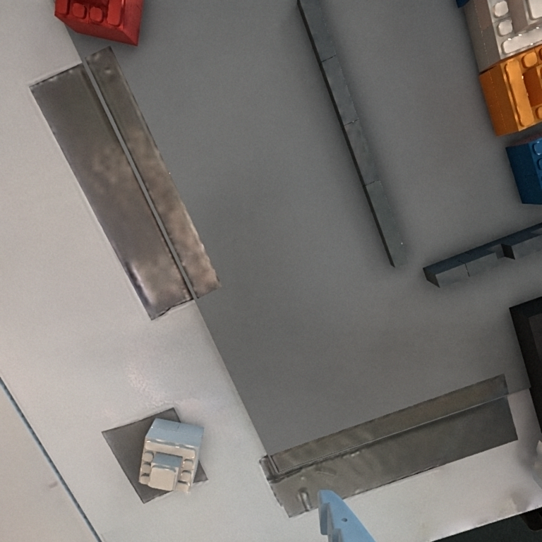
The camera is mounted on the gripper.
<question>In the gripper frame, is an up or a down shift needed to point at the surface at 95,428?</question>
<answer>Down</answer>
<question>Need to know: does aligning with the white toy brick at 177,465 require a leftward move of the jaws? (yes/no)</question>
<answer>Yes</answer>
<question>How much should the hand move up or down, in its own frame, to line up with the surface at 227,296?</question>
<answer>Up: 3.6 cm</answer>
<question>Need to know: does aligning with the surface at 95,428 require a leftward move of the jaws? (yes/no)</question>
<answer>Yes</answer>
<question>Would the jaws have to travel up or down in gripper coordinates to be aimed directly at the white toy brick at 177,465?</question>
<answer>Down</answer>
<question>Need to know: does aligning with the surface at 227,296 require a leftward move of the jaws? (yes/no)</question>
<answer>Yes</answer>
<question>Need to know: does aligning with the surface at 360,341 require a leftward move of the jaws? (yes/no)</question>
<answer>No</answer>
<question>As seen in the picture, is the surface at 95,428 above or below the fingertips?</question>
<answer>Above</answer>
